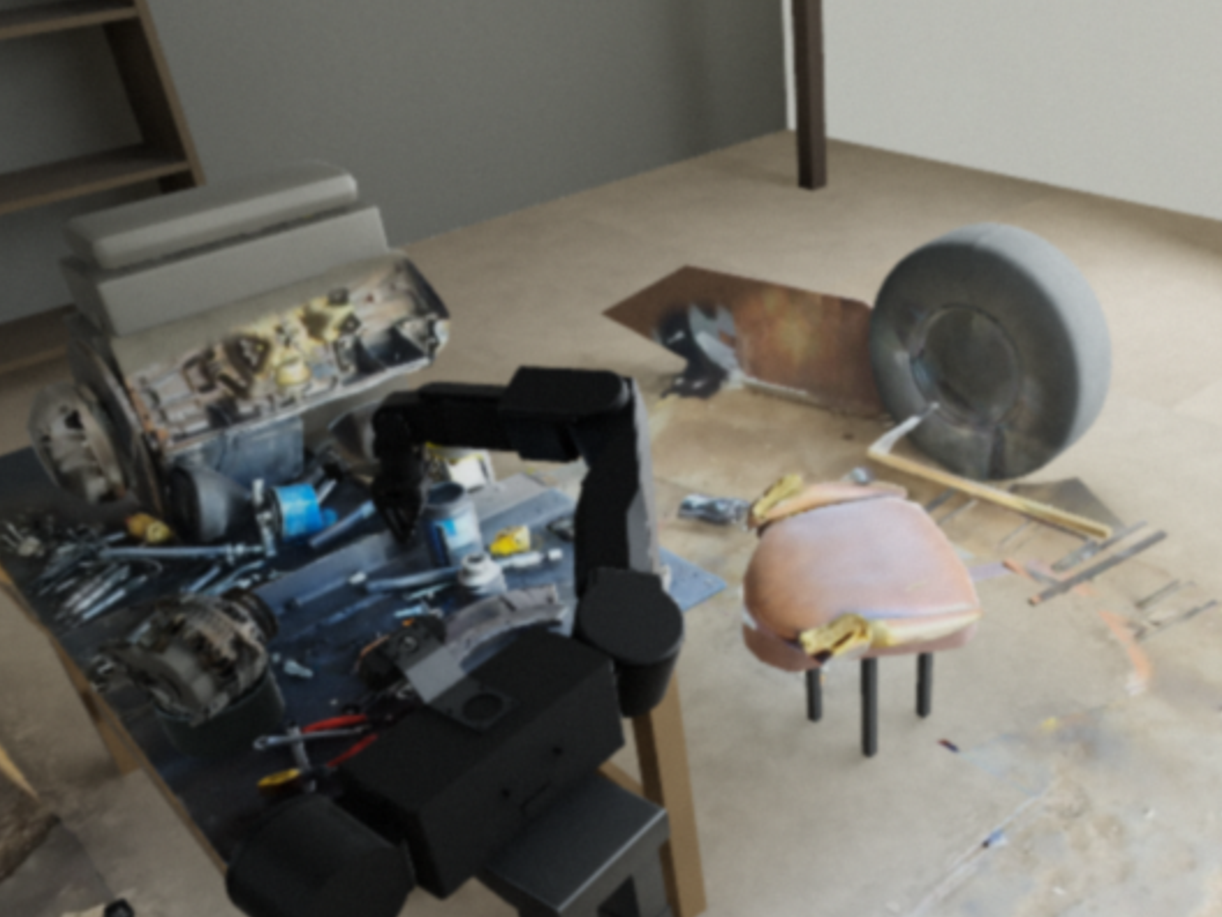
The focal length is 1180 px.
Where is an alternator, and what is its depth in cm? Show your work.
Pixel: (214, 656)
Edge pixels: (145, 689), (263, 599)
Size in the image = sqrt((263 - 145)^2 + (689 - 599)^2) = 148 px
True size: about 17.9 cm
Distance from the camera = focal length * true size / size in the image = 1180 * 17.9 / 148 = 142.7 cm
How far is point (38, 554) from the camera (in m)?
1.943
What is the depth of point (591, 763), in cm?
121.4
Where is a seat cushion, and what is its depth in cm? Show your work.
Pixel: (792, 607)
Edge pixels: (743, 580), (953, 550)
Size in the image = sqrt((953 - 743)^2 + (580 - 550)^2) = 212 px
True size: about 41.8 cm
Distance from the camera = focal length * true size / size in the image = 1180 * 41.8 / 212 = 232.7 cm
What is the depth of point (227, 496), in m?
1.908
